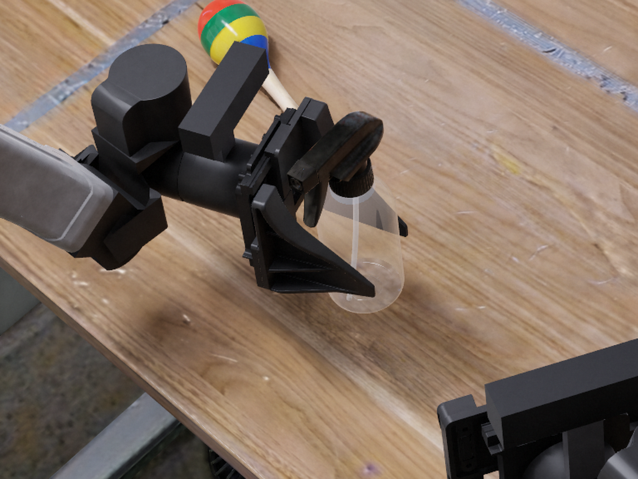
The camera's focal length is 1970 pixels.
Looking at pixel <2, 346> and pixel <498, 35>, the one further back is pixel <2, 346>.
Pixel <242, 274> appears at a camera distance of 1.60 meters.
Pixel <602, 11> lies at a distance from pixel <232, 198> of about 0.47 meters.
In the real scene, pixel <2, 346> and pixel <242, 274> are separated by 1.15 meters, point to point.
The distance from pixel <583, 349> to pixel <498, 35> is 0.34 meters.
Measured from the camera, pixel <8, 2> is 1.83 meters away.
The depth of pixel <602, 11> is 1.74 meters.
Pixel <232, 198> lies at roughly 1.44 meters from the camera.
